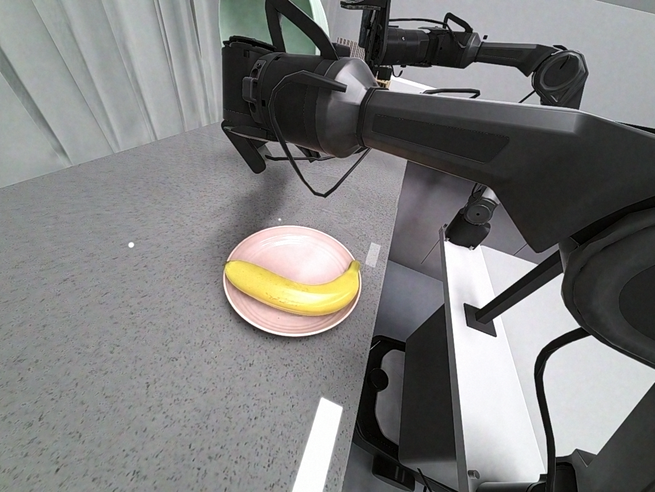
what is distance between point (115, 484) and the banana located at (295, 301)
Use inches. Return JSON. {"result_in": 7.6}
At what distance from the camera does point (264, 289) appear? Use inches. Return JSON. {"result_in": 10.3}
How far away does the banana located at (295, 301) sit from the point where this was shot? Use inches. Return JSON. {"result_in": 10.3}
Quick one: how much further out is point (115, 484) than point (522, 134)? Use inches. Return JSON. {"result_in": 3.2}
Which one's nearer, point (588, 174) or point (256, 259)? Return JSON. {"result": "point (588, 174)"}
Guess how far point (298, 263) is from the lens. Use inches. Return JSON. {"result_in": 13.8}
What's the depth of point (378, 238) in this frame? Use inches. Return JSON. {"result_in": 17.4}
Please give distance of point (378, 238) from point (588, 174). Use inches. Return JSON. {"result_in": 14.5}
